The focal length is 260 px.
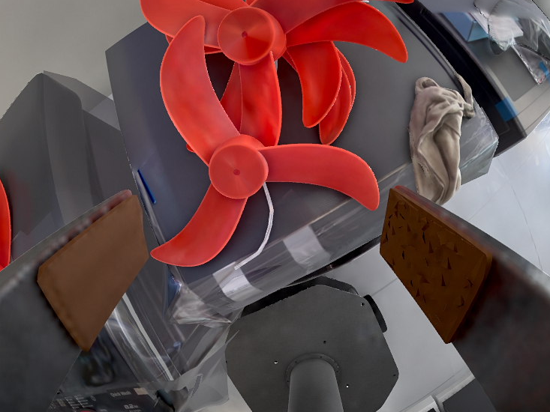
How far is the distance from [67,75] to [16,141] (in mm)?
1303

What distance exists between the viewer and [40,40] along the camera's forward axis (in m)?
0.71

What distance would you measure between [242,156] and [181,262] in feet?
0.60

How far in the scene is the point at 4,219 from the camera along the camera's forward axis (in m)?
0.24

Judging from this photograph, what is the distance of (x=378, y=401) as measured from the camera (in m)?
0.74

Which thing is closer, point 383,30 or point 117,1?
point 383,30

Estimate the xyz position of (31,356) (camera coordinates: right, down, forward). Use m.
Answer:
(-0.046, 0.029, 0.027)

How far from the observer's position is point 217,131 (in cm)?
28.1

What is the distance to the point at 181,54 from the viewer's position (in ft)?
0.79

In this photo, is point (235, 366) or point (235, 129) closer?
point (235, 129)

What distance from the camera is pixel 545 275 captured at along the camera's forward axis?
27mm

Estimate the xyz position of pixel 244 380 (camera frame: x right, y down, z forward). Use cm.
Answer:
(-11.1, 65.0, 80.0)

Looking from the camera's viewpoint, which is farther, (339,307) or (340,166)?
(339,307)

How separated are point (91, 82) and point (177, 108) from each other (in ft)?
5.12

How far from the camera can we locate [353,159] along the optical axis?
29.0cm

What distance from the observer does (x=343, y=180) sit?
1.016 feet

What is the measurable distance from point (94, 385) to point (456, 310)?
44.2 centimetres

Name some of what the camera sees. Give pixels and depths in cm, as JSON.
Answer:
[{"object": "thin white strand", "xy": [270, 225], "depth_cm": 34.3}, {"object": "beige cloth", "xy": [440, 118], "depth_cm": 30.0}, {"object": "red fan blade", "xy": [251, 167], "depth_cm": 28.2}]
